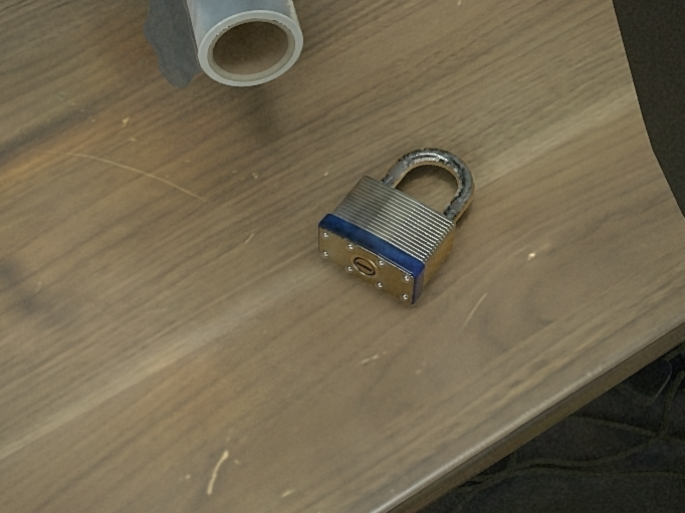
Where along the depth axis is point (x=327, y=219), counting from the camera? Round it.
60 centimetres
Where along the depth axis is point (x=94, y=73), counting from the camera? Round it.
69 centimetres
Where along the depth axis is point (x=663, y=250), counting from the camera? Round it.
62 centimetres
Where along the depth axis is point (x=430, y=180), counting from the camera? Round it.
65 centimetres
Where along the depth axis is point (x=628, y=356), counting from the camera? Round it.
59 centimetres
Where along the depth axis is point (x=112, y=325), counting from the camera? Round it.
61 centimetres
